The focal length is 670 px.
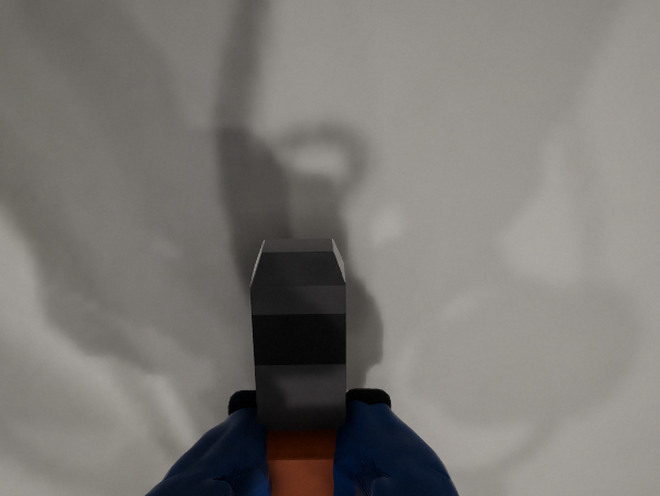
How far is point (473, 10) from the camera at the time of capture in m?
0.136

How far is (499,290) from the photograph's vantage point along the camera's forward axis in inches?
6.24

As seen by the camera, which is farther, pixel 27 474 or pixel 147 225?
pixel 27 474

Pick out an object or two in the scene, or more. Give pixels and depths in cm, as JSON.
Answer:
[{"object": "rack", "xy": [292, 369], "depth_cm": 13.1}]

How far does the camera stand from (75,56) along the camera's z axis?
0.138 metres

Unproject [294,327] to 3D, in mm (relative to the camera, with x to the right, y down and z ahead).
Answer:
(-7, 15, 128)

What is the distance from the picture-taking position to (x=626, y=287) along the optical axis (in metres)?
0.159

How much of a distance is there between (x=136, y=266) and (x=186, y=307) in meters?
0.015

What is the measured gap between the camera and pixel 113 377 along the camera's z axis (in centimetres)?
16.6

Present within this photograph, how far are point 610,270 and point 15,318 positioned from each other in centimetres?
14.2

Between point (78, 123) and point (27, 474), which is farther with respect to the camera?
point (27, 474)

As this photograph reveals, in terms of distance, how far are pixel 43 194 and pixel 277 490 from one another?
82mm

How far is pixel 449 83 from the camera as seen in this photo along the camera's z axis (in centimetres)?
14.1

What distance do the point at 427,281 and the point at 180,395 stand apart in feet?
0.225

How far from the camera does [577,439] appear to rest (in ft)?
0.573

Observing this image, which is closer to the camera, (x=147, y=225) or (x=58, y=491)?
(x=147, y=225)

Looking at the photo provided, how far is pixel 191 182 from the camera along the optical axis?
0.148 metres

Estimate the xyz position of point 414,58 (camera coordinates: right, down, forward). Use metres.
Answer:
(0.018, -0.039, 0.139)
